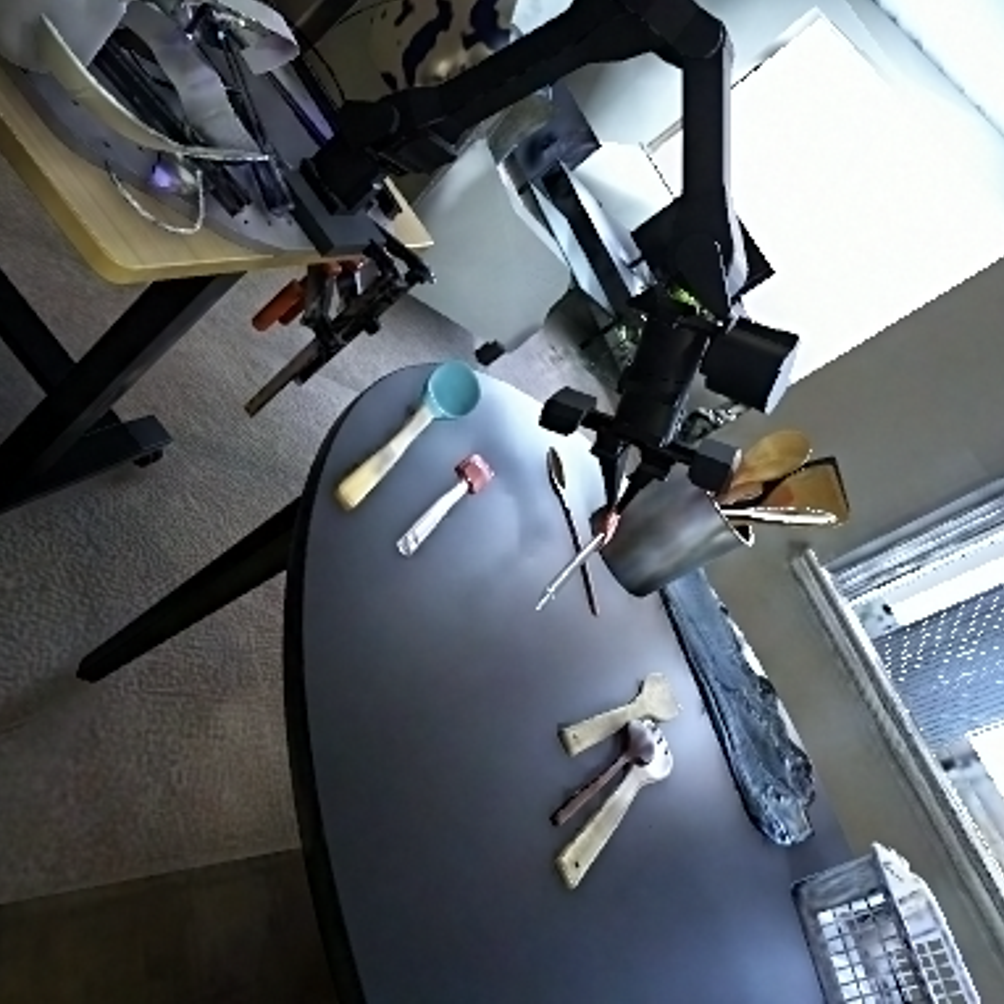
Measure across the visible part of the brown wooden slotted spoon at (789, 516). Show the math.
True size ≈ 11.7 cm
Edges: (726, 516), (835, 516)
Apparent size = 835 − 726 = 109 px
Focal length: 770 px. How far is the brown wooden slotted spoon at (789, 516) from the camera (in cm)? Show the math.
Distance = focal length × true size ÷ apparent size = 770 × 11.7 ÷ 109 = 82.7 cm
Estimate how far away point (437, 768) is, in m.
0.53
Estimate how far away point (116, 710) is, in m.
1.19
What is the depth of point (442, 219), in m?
2.52
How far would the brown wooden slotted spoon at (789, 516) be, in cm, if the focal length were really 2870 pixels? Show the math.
Distance = focal length × true size ÷ apparent size = 2870 × 11.7 ÷ 109 = 308.1 cm
